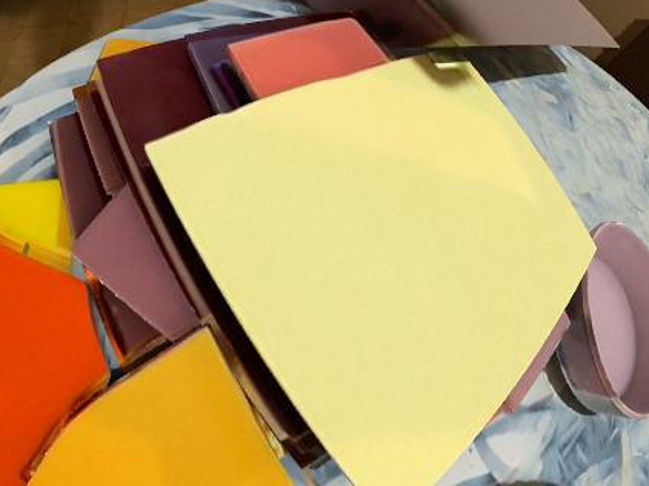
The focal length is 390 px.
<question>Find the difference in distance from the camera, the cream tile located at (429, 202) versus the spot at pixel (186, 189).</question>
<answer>The gap is 27 mm.</answer>
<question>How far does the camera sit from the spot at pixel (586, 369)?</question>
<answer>145 mm.</answer>
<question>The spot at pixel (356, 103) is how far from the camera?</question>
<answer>122 mm.</answer>
